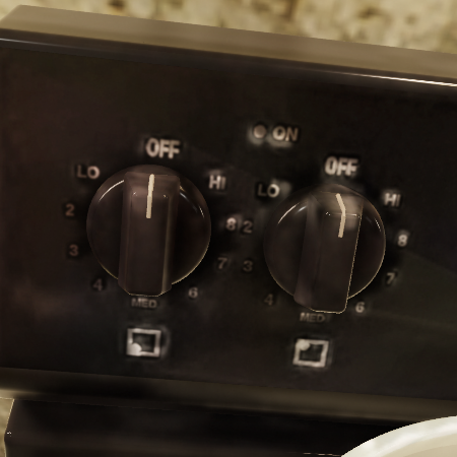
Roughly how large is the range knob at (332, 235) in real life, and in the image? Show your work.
True size ≈ 5.0 cm
Edges: (281, 287), (368, 200)
Size in pixels = √((368 - 281)² + (287 - 200)²) = 123 px
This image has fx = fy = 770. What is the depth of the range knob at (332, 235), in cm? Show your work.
Depth = focal length · true size / size in pixels = 770 · 5.0 / 123 = 31.3 cm
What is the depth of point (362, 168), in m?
0.315
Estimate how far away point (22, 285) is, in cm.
32.7
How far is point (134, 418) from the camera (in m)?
0.411
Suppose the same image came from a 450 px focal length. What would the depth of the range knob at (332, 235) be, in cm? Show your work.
Depth = focal length · true size / size in pixels = 450 · 5.0 / 123 = 18.3 cm
